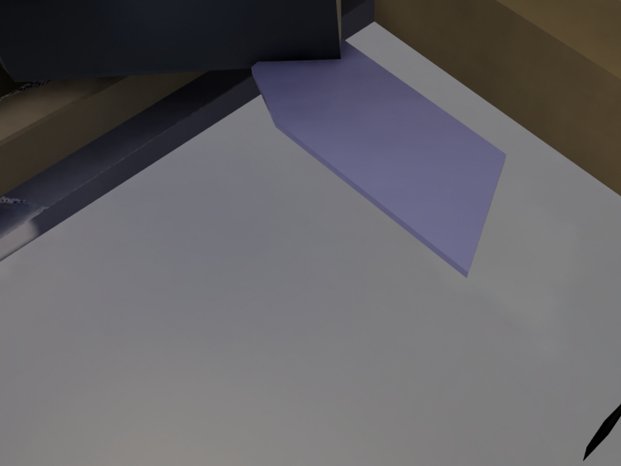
(1) Work out how far the point at (180,58) is from the lavender sheet @ (458,178). Measure in m.
Solution: 0.132 meters
(2) How far away from the viewer does the lavender sheet @ (458,178) sit? Measure in m.
Solution: 0.328 meters
(3) The point at (382,90) is how far from the camera? Measure in m.
Solution: 0.357 meters
(4) Estimate depth: the point at (167,33). Measure in m.
Solution: 0.358 meters
(5) The point at (96,13) — depth? Measure in m.
Solution: 0.350 meters
(6) What's the as-the-crow-flies distance from the point at (297,80) to the point at (319,21)? Measure in m.
Solution: 0.026 meters
(7) How far off is the point at (382,90) from the point at (276,62)? Measure in m.
Solution: 0.049 meters
(8) How far is the point at (297,80) from where the picture was taken? Measure in m.
Solution: 0.363 meters
